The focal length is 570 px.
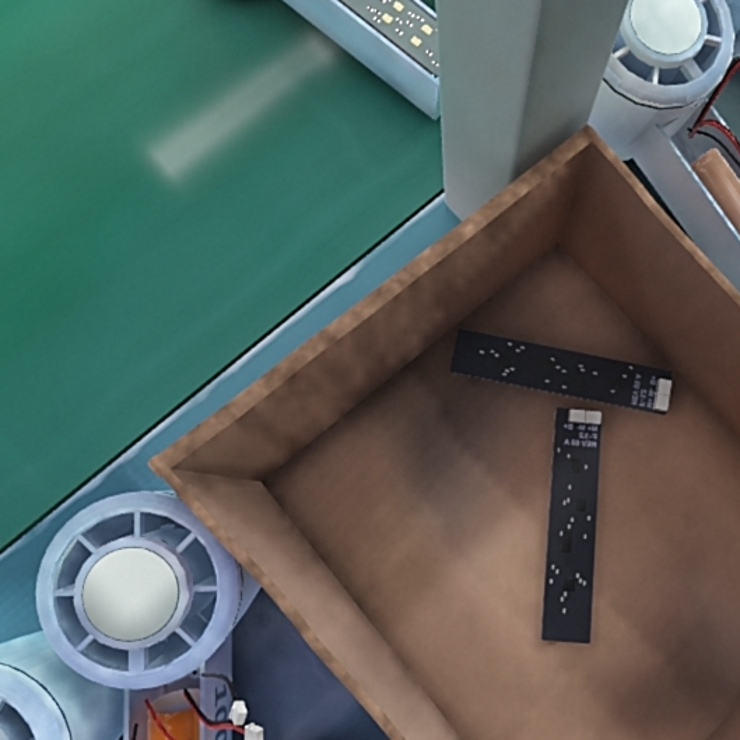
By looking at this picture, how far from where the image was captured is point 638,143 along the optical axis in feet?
0.762

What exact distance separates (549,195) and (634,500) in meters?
0.126

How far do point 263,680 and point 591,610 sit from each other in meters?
0.132

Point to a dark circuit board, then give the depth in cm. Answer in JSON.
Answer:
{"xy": [560, 605], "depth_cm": 21.2}

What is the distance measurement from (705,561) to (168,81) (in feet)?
1.060

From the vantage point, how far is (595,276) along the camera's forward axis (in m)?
0.238

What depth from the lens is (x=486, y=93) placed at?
0.556 ft

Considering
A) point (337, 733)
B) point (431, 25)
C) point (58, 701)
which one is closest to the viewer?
point (58, 701)

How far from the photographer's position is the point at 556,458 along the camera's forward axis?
8.88 inches

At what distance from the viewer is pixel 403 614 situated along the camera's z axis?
0.224 m

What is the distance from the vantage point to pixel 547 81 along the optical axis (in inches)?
6.05

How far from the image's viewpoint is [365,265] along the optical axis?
26.5 centimetres

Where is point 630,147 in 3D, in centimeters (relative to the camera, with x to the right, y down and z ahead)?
(11.5, -9.6, 23.9)

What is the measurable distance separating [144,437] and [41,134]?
148mm

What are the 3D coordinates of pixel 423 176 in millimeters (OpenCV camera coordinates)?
(29, -88, 274)

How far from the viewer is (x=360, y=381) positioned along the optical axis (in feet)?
0.737

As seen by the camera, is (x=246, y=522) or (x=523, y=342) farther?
(x=523, y=342)

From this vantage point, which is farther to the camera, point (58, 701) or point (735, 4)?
point (735, 4)
